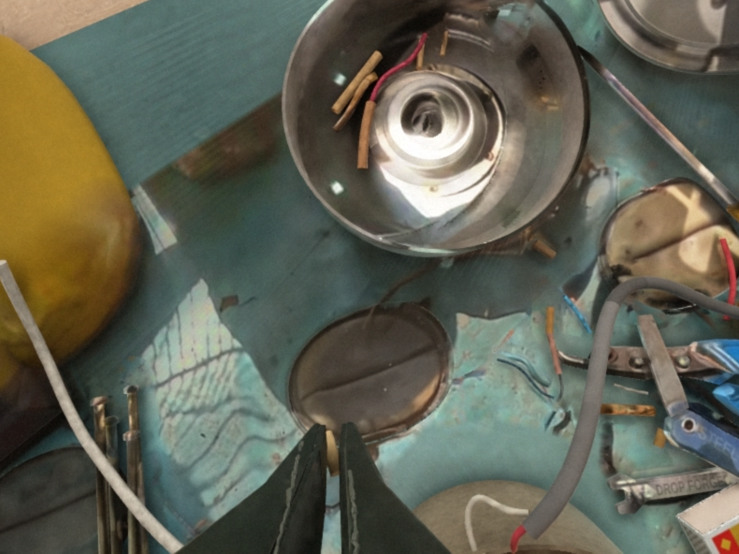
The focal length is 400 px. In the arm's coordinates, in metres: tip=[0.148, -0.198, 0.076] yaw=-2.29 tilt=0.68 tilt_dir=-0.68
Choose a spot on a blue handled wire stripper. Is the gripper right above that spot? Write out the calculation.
Blue handled wire stripper: pixel (713, 369)
Going straight down, the gripper lands at: (349, 358)
Error right in the image ≈ 0.166 m
Error up in the image ≈ -0.002 m
Image right, in the arm's axes = (cos(yaw), sin(yaw)) = (cos(-2.29), sin(-2.29)) = (-0.659, -0.752)
Image up, in the arm's axes = (-sin(yaw), cos(yaw)) = (0.752, -0.659)
Move = error right × image right + error up × image up = 0.166 × (-0.659, -0.752) + (-0.002) × (0.752, -0.659) = (-0.111, -0.124) m
Goal = tip + move = (0.148, -0.198) + (-0.111, -0.124) = (0.037, -0.322) m
Distance to move = √((-0.111)² + (-0.124)²) = 0.166 m
Lined up (within 0.02 m)? 0.166 ≥ 0.02, so no
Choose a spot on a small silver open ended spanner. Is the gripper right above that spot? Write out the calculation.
Small silver open ended spanner: pixel (640, 488)
Going straight down, the gripper lands at: (349, 358)
Error right in the image ≈ 0.130 m
Error up in the image ≈ -0.055 m
Image right, in the arm's axes = (cos(yaw), sin(yaw)) = (cos(-2.29), sin(-2.29)) = (-0.659, -0.752)
Image up, in the arm's axes = (-sin(yaw), cos(yaw)) = (0.752, -0.659)
Move = error right × image right + error up × image up = 0.130 × (-0.659, -0.752) + (-0.055) × (0.752, -0.659) = (-0.127, -0.062) m
Goal = tip + move = (0.148, -0.198) + (-0.127, -0.062) = (0.021, -0.260) m
Distance to move = √((-0.127)² + (-0.062)²) = 0.141 m
Lined up (within 0.02 m)? 0.141 ≥ 0.02, so no
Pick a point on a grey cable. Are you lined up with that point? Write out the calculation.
Grey cable: pixel (558, 489)
Going straight down, the gripper lands at: (349, 358)
Error right in the image ≈ 0.070 m
Error up in the image ≈ -0.031 m
Image right, in the arm's axes = (cos(yaw), sin(yaw)) = (cos(-2.29), sin(-2.29)) = (-0.659, -0.752)
Image up, in the arm's axes = (-sin(yaw), cos(yaw)) = (0.752, -0.659)
Move = error right × image right + error up × image up = 0.070 × (-0.659, -0.752) + (-0.031) × (0.752, -0.659) = (-0.069, -0.032) m
Goal = tip + move = (0.148, -0.198) + (-0.069, -0.032) = (0.079, -0.230) m
Distance to move = √((-0.069)² + (-0.032)²) = 0.076 m
Lined up (within 0.02 m)? 0.076 ≥ 0.02, so no
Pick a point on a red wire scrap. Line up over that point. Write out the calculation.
Red wire scrap: pixel (371, 108)
Going straight down, the gripper lands at: (349, 358)
Error right in the image ≈ 0.011 m
Error up in the image ≈ 0.120 m
Image right, in the arm's axes = (cos(yaw), sin(yaw)) = (cos(-2.29), sin(-2.29)) = (-0.659, -0.752)
Image up, in the arm's axes = (-sin(yaw), cos(yaw)) = (0.752, -0.659)
Move = error right × image right + error up × image up = 0.011 × (-0.659, -0.752) + 0.120 × (0.752, -0.659) = (0.083, -0.087) m
Goal = tip + move = (0.148, -0.198) + (0.083, -0.087) = (0.231, -0.285) m
Distance to move = √(0.083² + (-0.087)²) = 0.120 m
Already lined up (within 0.02 m)? 0.120 ≥ 0.02, so no
